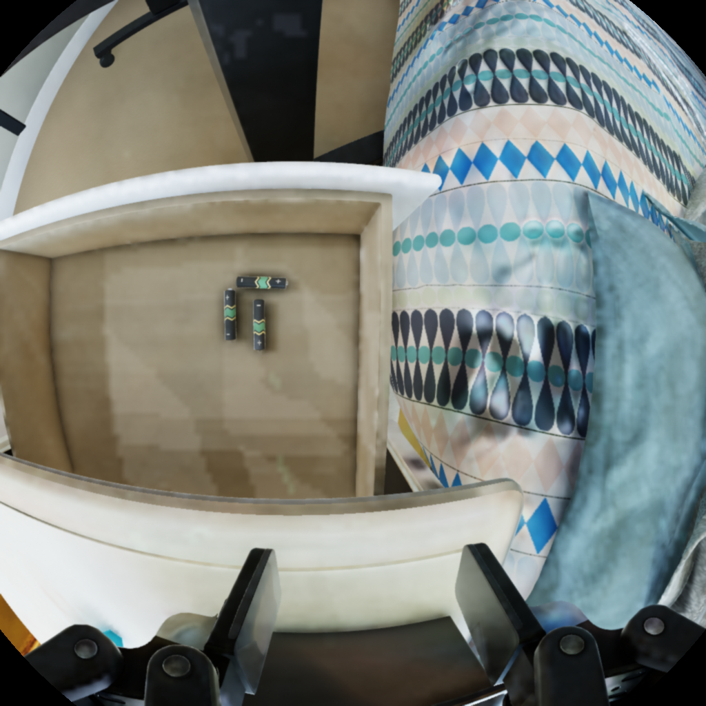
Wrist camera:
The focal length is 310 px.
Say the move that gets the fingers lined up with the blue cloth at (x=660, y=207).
right: 11.6 inches, up: 7.9 inches
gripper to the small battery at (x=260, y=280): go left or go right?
left
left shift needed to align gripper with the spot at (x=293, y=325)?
yes
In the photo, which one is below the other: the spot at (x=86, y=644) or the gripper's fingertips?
the spot at (x=86, y=644)
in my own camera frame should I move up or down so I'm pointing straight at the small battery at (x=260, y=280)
up
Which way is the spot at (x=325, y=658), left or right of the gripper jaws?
left
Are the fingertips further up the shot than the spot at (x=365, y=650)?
yes
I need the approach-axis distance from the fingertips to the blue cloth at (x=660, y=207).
3.9 inches
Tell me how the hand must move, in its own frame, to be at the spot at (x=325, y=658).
left: 0.7 inches, down: 3.5 inches, forward: 0.9 inches
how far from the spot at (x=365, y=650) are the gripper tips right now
3.7 inches
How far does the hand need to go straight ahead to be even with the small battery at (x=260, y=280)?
6.7 inches
